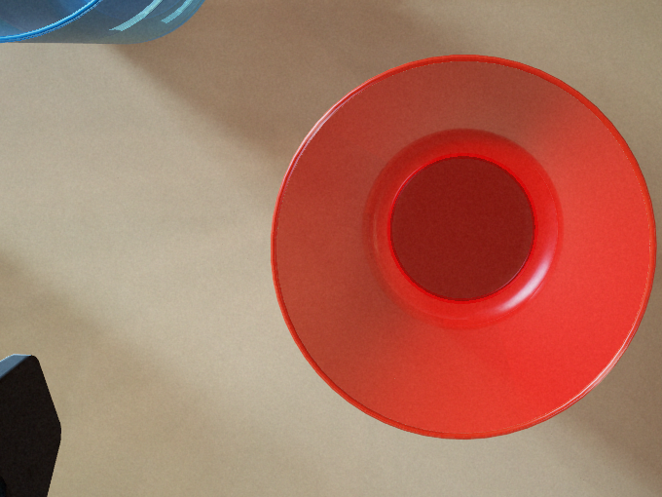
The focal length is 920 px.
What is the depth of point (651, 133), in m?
0.260
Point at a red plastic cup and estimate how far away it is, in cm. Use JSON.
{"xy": [502, 293], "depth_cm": 26.9}
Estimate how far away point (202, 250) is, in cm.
27.7
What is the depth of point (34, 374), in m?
0.112
